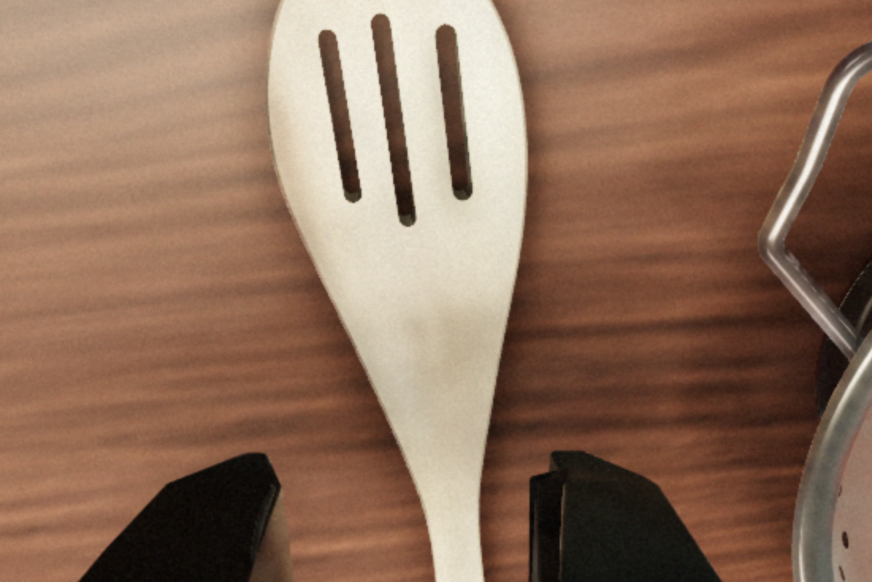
Q: Are the gripper and the point at column 40, row 224 aligned to within 0.9 inches?
A. No B. Yes
A: A
Q: Are my finger tips less than 6 inches off from the point at column 717, row 153?
A. Yes B. No
A: A
Q: How should the TCP move, along its own three axes, to reach the light slotted wooden spoon seen at column 406, row 276 in inches?
A: left by 0.1 inches / up by 0.5 inches / forward by 1.4 inches
Q: In the approach direction, what's the distance between the fingertips and the point at column 40, row 224?
A. 2.9 inches B. 6.0 inches C. 1.4 inches D. 12.4 inches
A: C
